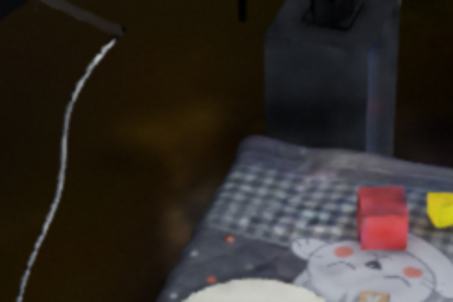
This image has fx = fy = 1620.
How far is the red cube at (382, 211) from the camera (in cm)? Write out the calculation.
Actual span: about 6.9 cm
Opposite edges: (382, 187), (382, 249)
Span in the image = 249 - 187 = 62 px
Distance from the camera = focal length * actual span / span in the image = 1620 * 6.9 / 62 = 180.3 cm
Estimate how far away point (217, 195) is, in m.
1.893
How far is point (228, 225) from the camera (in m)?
1.841
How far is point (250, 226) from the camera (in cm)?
183.6
